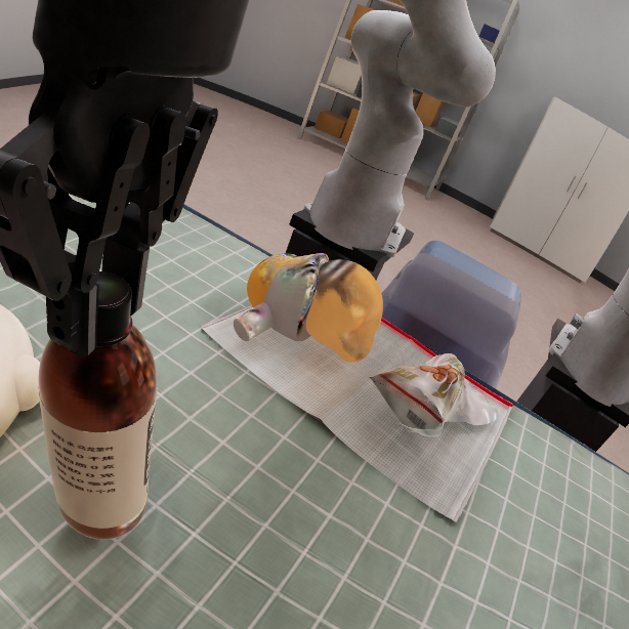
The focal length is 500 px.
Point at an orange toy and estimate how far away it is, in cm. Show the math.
Location: (311, 298)
Opposite edges: (247, 289), (382, 317)
Apparent span = sqrt((382 - 247)^2 + (317 - 289)^2) = 138 px
Real span: about 15.5 cm
Distance = focal length * real span / apparent span = 500 * 15.5 / 138 = 56.2 cm
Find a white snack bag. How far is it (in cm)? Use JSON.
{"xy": [416, 405], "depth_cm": 47.6}
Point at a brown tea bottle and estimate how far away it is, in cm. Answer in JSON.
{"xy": [111, 380], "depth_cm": 21.8}
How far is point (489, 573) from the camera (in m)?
0.412
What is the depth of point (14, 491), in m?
0.326
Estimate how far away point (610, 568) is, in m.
0.453
